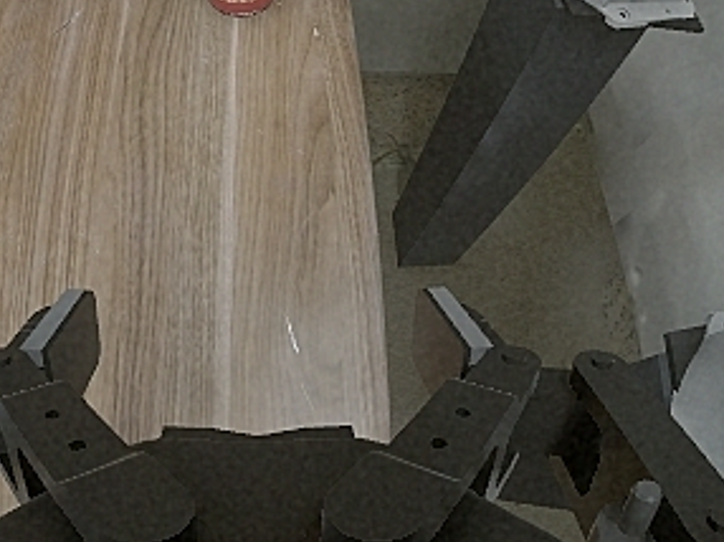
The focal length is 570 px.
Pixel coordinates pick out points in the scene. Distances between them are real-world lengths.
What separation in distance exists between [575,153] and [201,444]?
5.367 ft

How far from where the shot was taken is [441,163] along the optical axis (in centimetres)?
99.3

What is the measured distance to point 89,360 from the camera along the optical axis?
13.2 centimetres

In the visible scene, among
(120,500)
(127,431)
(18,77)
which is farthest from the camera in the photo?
(18,77)

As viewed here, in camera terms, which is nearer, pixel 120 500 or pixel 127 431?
pixel 120 500

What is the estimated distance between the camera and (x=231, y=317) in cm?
39.3

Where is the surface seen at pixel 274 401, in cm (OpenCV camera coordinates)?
(-5.7, 9.0, 38.1)

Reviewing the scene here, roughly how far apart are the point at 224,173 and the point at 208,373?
0.507 ft

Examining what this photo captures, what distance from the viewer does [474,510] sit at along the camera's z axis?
0.07 meters

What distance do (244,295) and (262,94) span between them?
0.565 ft

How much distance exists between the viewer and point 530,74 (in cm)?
65.7

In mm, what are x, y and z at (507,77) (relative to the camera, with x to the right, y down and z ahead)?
(195, -240, 691)

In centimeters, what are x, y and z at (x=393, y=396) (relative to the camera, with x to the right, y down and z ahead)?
(7.6, 28.1, 126.6)

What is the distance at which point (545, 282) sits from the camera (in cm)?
140.8

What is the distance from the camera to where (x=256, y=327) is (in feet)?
1.29

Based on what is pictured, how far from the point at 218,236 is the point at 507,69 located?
0.47 meters

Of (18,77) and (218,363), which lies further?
(18,77)

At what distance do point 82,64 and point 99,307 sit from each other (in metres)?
0.23

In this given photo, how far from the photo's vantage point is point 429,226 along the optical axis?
111.7 centimetres

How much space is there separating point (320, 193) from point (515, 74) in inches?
14.75

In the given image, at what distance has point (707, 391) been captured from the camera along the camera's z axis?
393 mm

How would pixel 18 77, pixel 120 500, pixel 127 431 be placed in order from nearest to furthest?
1. pixel 120 500
2. pixel 127 431
3. pixel 18 77
